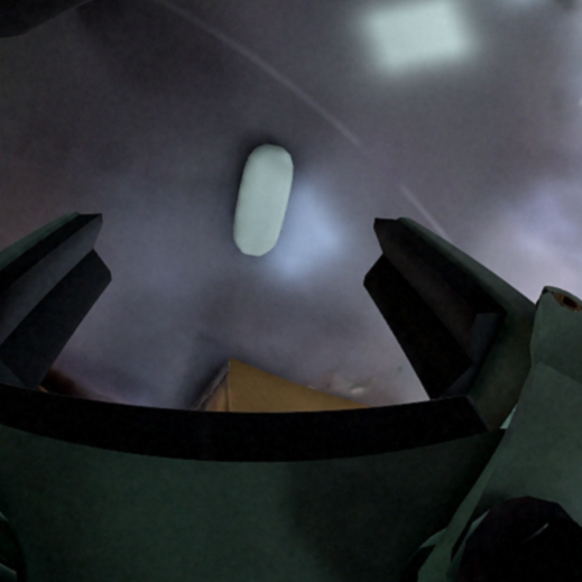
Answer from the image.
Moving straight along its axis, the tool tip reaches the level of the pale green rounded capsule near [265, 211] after 6 centimetres.
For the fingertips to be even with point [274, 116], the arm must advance 7 centimetres.
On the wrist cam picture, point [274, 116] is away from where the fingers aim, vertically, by 4 centimetres up.
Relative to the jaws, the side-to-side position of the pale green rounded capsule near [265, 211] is 1 centimetre to the right.
